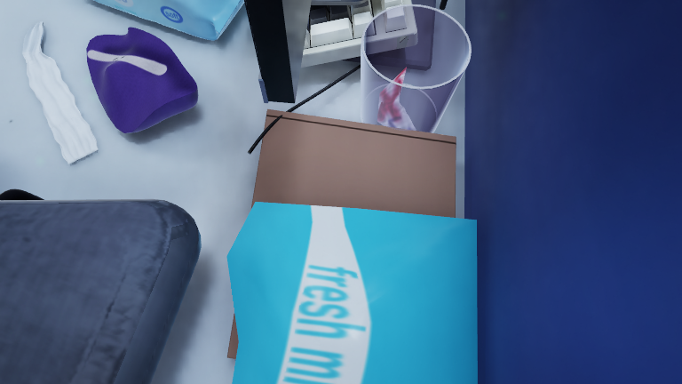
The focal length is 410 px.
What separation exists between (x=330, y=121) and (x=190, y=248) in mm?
161

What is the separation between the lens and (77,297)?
20.3cm

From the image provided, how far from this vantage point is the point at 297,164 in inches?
12.71

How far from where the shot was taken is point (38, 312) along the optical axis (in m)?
0.200

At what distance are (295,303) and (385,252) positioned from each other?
6.5 cm

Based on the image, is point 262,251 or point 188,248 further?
point 262,251

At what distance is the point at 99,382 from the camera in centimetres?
19.0

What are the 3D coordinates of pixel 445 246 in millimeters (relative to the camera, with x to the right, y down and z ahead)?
(69, 36, 272)

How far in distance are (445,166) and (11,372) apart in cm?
28.8

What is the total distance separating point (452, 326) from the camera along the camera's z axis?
0.251 meters

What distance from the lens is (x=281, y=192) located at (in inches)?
12.31

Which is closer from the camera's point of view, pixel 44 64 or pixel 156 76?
pixel 156 76

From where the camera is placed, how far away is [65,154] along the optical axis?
357mm

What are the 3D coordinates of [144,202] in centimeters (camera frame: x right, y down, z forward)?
(-11.0, 0.6, 23.0)

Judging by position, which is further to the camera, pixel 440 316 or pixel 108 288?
pixel 440 316

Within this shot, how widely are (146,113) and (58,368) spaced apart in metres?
0.210

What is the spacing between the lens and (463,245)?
276 mm
